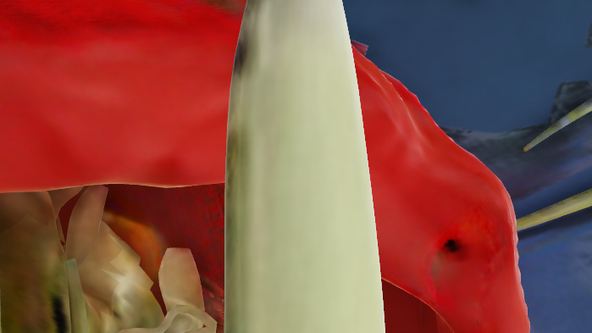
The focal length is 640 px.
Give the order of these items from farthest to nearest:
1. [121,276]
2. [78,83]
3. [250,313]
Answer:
[121,276]
[78,83]
[250,313]

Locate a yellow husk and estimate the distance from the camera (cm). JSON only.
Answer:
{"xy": [552, 129], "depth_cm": 27.7}

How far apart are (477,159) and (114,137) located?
4.62 inches

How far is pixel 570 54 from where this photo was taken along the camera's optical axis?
0.931 ft

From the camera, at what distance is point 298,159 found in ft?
0.333

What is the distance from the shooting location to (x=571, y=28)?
0.285 metres

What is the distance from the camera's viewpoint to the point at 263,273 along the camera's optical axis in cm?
10.0

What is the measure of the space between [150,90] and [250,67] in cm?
7.1

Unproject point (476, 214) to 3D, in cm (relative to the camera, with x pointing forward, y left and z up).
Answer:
(20.4, -5.7, -1.5)

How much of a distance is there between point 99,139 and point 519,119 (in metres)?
0.187

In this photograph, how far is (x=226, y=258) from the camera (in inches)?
4.13

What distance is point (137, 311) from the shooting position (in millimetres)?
264

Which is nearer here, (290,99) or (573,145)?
(290,99)

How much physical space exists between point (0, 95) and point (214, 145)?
2.24 inches

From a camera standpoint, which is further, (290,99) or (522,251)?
(522,251)

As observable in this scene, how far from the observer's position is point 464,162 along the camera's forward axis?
8.31 inches

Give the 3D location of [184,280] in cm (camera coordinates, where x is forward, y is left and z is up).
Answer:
(26.2, 4.6, -4.7)

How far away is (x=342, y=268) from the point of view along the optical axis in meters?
0.100
